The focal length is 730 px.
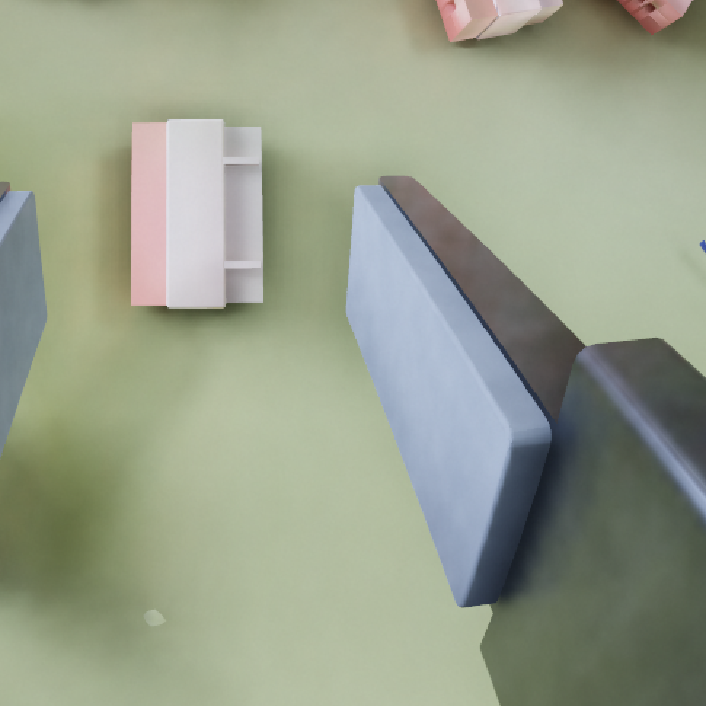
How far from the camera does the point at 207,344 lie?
0.129 m

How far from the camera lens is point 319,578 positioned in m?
0.137

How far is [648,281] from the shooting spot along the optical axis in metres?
0.147

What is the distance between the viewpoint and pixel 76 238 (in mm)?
123

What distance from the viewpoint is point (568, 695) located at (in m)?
0.043

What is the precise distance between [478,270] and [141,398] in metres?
0.081

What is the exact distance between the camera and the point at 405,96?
13.4 centimetres

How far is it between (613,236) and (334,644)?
98mm

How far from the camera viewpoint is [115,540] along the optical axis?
5.06 inches

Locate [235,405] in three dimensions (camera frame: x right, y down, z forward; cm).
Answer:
(-2.1, 1.0, 13.1)

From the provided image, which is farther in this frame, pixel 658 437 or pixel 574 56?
pixel 574 56

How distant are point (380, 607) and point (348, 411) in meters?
0.040

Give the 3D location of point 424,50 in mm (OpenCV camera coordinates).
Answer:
(15, -58, 134)

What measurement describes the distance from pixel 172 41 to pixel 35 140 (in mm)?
32

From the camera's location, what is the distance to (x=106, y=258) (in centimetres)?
12.4

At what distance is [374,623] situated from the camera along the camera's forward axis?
0.140 m

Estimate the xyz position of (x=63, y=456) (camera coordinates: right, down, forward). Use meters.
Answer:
(-0.051, 0.020, 0.125)

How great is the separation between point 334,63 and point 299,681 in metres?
0.121

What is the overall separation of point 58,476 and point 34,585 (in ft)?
0.076
